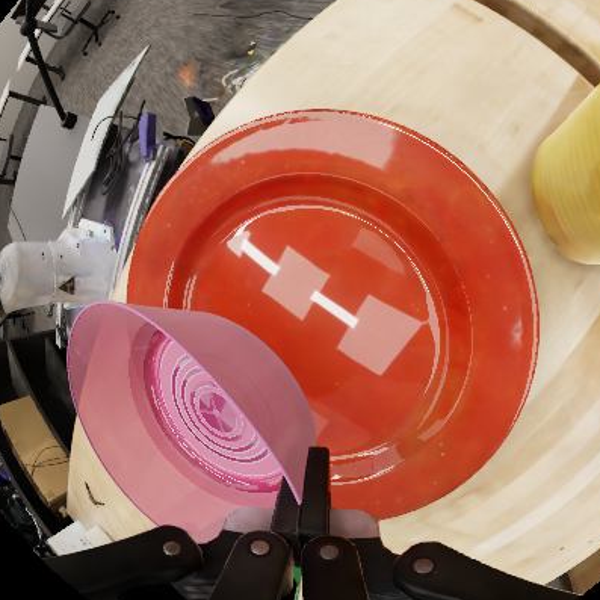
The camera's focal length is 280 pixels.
Along the viewing direction, how far away is the pink bowl at [204, 432]? Round it. Answer in a sentence. Answer: The range from the camera to the pink bowl at [204, 432] is 13 centimeters.
depth check: the point at [517, 109] vs the point at [303, 15], which is farther
Answer in a sentence. Answer: When the point at [517, 109] and the point at [303, 15] are compared by camera distance, the farther is the point at [303, 15].
Need depth of the point at [378, 396] from the camera. Round it. Answer in a sentence. Answer: The point at [378, 396] appears at a camera distance of 15 centimeters.
Estimate the camera's range to the point at [303, 23]. Round it. Answer in a sentence. Answer: The camera sees the point at [303, 23] at a depth of 98 centimeters.
How far is the point at [377, 61] from where the picture was taken? Round it. Tell me briefly. Answer: The point at [377, 61] is at a depth of 13 centimeters.
checking depth order, the point at [544, 340] or the point at [176, 259] nearer the camera? Answer in a sentence. Answer: Weighing the point at [544, 340] against the point at [176, 259] for camera distance, the nearer is the point at [544, 340].
